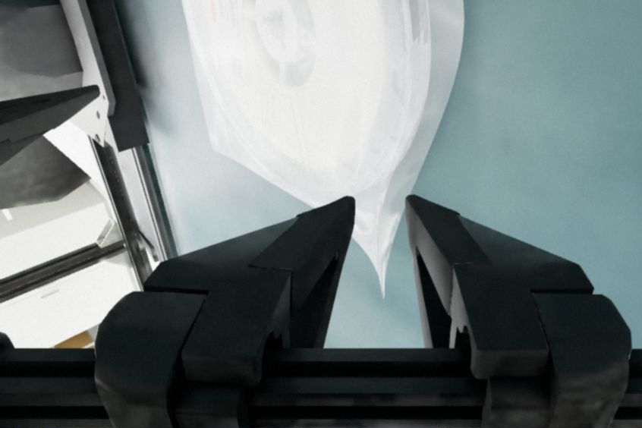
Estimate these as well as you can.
How deep is the point at <607, 129> relative to the fingertips, in the gripper's pointing direction?
[a] 4 cm
[b] 2 cm
[c] 1 cm
[d] 7 cm
-> c
How far should I advance the hand so its fingertips are level with the point at <553, 150>, in centimeters? Roughly is fine.
-> 2 cm.
What's the camera depth reading for the point at <257, 218>?
[a] 118 cm
[b] 67 cm
[c] 38 cm
-> c
How far laterally do the gripper fingers have to travel to be aligned with the point at <257, 218>?
[a] right 9 cm
[b] left 9 cm
-> b
left or right to line up w/ the point at <553, 150>?
[a] right
[b] left
-> a
